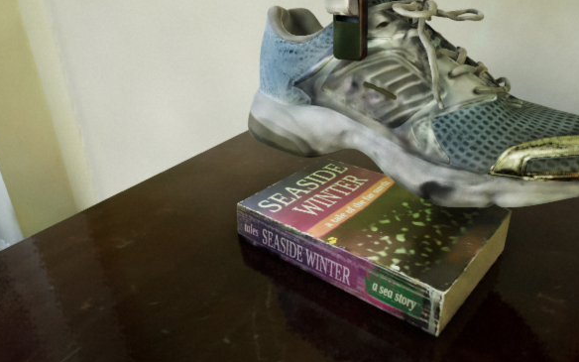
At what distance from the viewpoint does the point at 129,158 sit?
4.224 ft

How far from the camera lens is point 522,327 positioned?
268mm

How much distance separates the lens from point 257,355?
259 millimetres

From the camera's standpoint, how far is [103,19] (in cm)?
111.1

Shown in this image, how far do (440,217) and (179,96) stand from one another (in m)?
0.85

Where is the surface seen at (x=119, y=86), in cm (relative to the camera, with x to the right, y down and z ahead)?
(-43.8, -24.3, 118.1)

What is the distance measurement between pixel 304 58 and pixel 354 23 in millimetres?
50

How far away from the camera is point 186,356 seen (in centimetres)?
26.1

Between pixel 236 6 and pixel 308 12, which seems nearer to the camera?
pixel 308 12

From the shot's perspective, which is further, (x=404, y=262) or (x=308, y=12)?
(x=308, y=12)

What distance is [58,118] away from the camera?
1.44m

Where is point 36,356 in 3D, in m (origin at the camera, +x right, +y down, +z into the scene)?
(-0.147, 0.102, 0.266)

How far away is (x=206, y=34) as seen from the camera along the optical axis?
93.0cm

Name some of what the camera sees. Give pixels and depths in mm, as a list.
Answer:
- book (329, 220): 325 mm
- grey shoe (410, 121): 276 mm

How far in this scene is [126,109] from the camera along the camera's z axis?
1203 mm

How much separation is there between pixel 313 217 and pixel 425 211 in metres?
0.08

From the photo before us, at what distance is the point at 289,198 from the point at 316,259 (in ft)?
0.20

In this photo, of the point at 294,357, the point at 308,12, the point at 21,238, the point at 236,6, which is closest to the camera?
the point at 294,357
